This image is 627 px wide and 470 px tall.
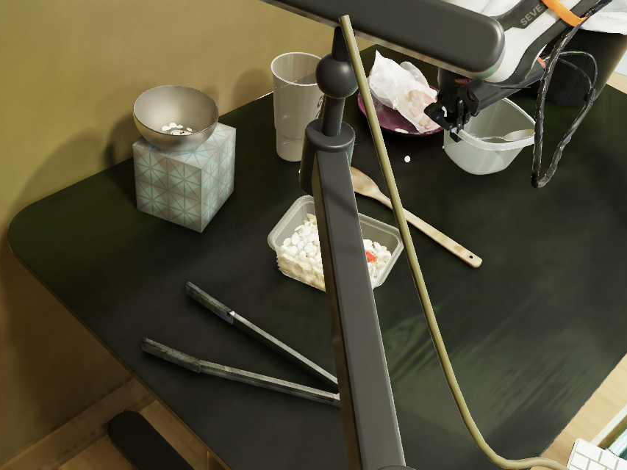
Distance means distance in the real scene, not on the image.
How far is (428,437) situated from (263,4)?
2.597ft

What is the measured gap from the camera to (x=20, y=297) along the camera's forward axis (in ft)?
4.271

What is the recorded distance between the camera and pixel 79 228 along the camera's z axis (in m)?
1.171

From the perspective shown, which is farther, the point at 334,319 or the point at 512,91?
the point at 512,91

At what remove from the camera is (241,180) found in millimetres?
1290

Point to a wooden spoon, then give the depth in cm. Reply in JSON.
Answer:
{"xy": [424, 228], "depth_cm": 123.7}

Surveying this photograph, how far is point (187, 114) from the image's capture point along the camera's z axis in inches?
46.14

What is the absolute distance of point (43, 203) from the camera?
3.944 feet

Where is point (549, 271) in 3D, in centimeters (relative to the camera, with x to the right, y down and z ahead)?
(37.7, 5.8, 120.8)

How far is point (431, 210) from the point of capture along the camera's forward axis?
4.216 feet

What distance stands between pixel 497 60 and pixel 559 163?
3.570 ft

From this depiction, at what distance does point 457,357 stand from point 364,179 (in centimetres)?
38.3

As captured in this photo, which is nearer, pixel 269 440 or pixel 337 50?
pixel 337 50

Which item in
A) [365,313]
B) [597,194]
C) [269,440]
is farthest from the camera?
[597,194]

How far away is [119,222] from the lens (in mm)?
1189

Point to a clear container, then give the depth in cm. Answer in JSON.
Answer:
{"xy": [297, 219], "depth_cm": 116.9}

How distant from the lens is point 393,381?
3.360ft

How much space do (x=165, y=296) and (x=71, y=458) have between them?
2.462 ft

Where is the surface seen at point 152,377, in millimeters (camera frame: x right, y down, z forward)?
(-208, 185, 991)

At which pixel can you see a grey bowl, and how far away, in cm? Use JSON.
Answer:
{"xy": [176, 108], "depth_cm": 117.0}
